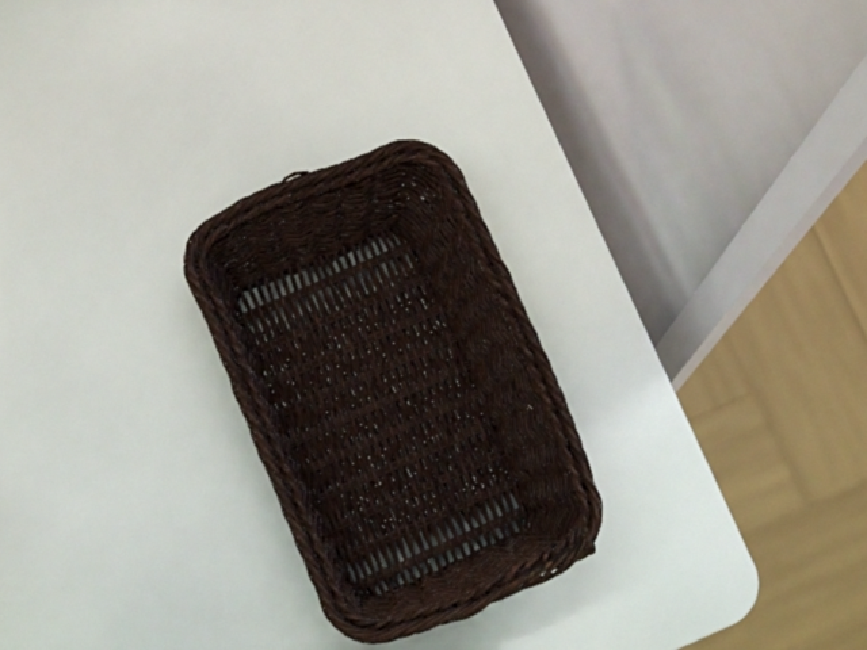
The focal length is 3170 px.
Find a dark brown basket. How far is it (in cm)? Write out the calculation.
Position in the image: (295, 224)
Endpoints: (306, 170), (486, 606)
Size in the image = √((486 − 306)² + (606 − 170)²) = 472 px
Real size ≈ 30.7 cm
Depth = focal length × real size / size in the image = 3170 × 30.7 / 472 = 206.2 cm
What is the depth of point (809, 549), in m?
2.907
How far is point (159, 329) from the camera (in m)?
2.140
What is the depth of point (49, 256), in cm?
214.5
